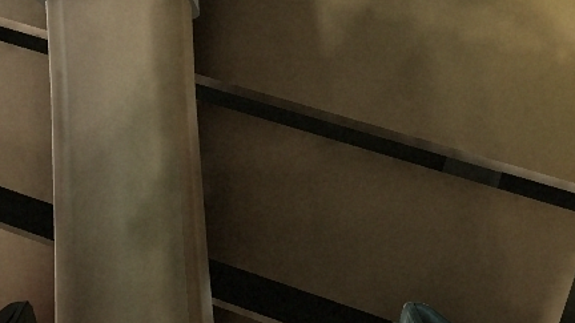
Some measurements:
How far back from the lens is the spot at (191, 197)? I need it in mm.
114 mm, roughly.

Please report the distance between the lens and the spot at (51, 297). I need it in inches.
About 5.3 in from the camera.

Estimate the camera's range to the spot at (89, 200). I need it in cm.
That's 11.0 cm.

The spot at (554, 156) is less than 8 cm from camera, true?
No.

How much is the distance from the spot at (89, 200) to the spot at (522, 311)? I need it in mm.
I get 99 mm.

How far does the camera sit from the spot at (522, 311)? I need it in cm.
The camera is 14.0 cm from the spot at (522, 311).

